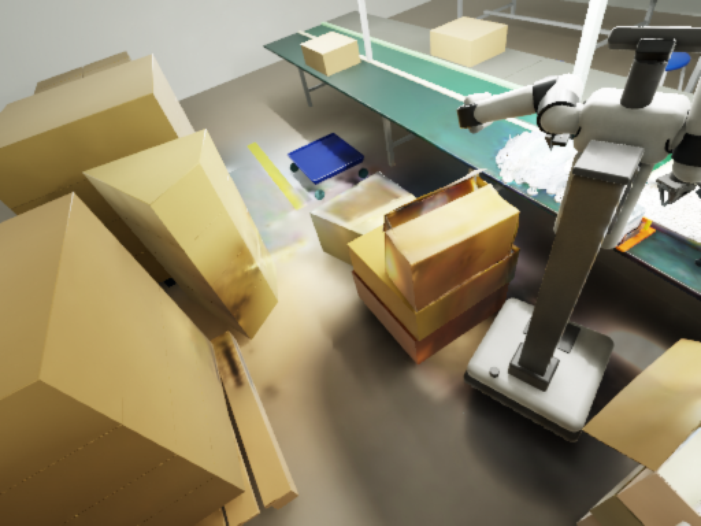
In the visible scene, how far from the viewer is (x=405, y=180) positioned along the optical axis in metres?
2.967

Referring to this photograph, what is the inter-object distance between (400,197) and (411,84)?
32.14 inches

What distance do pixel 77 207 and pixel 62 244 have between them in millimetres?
261

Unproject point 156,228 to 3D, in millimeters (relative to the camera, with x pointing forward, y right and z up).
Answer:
(1647, -874, 158)

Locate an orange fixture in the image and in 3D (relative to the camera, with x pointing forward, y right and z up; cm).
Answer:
(644, 232), at (125.3, 100.8, 10.6)

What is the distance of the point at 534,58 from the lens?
2334 millimetres

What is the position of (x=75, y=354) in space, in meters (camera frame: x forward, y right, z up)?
(0.909, -0.684, -0.227)

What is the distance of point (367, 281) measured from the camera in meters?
1.950

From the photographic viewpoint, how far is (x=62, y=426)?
2.830 ft

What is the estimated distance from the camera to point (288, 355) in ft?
6.800

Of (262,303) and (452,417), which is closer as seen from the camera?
(452,417)

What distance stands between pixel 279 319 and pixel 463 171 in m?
1.825

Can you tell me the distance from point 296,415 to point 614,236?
60.64 inches

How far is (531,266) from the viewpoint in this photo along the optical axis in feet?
7.085

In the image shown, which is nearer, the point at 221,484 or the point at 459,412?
the point at 221,484

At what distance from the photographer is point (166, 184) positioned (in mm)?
1532

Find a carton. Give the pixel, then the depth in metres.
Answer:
(429,318), 1.626 metres

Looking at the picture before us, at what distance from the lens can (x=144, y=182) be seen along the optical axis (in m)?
1.578
